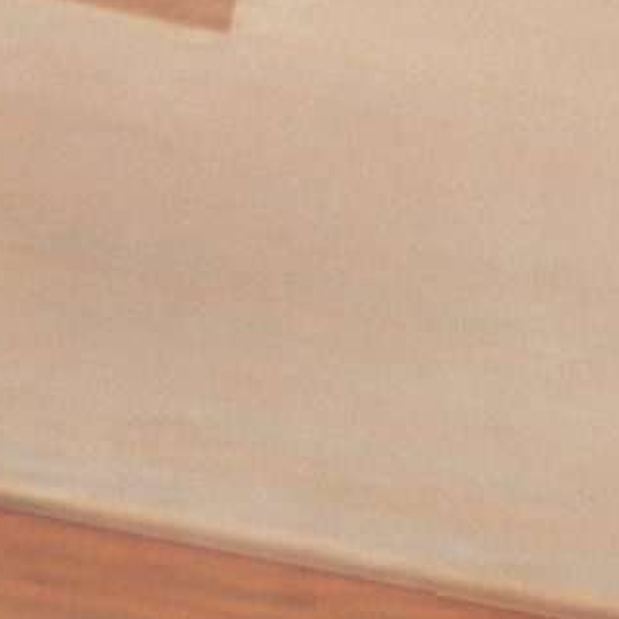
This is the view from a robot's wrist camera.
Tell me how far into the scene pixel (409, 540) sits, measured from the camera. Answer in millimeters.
About 223 millimeters from the camera.
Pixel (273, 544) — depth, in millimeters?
The camera is 221 millimeters from pixel (273, 544).
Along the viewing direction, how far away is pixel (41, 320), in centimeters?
The depth is 21.2 centimeters.
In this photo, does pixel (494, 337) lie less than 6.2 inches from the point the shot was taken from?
no
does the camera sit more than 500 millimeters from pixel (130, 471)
no
